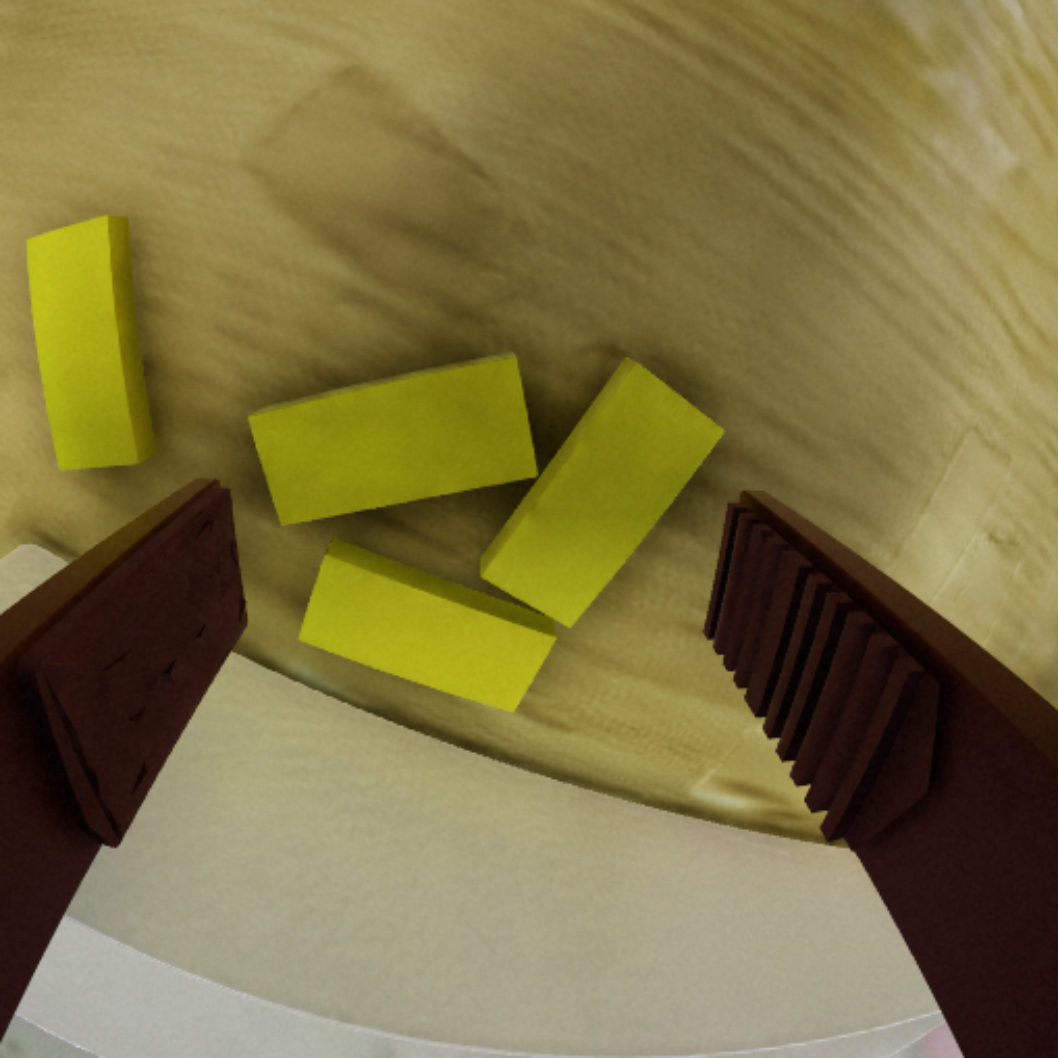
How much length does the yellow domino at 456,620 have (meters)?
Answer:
about 0.045 meters
